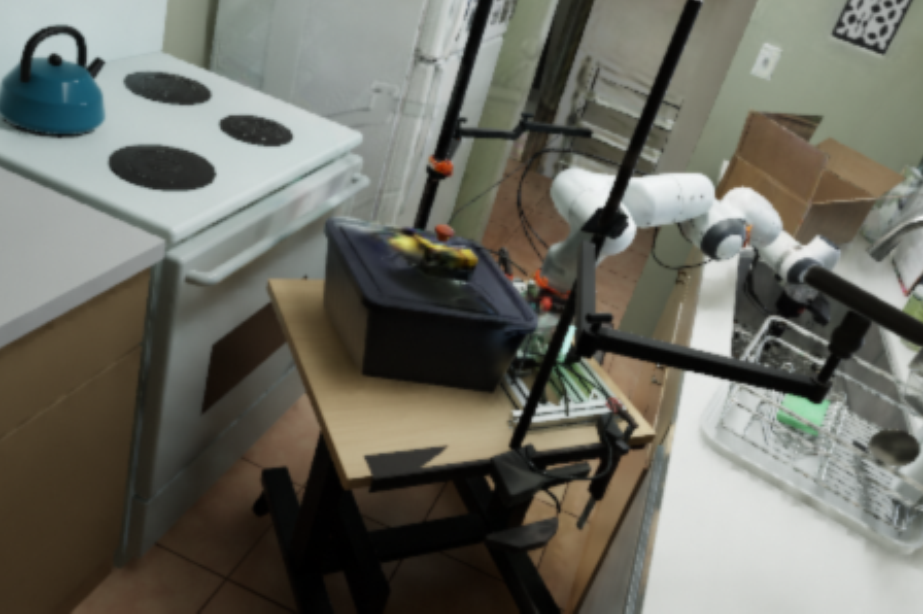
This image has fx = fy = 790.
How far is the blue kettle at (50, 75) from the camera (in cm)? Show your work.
Real span ~ 20.6 cm
Endpoints: (50, 27), (50, 133)
Span in pixels = 133 - 27 = 106 px
Distance = focal length * real span / span in pixels = 790 * 20.6 / 106 = 153.5 cm
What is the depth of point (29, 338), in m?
1.209
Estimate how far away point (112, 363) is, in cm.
145.5
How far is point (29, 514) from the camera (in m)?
1.388
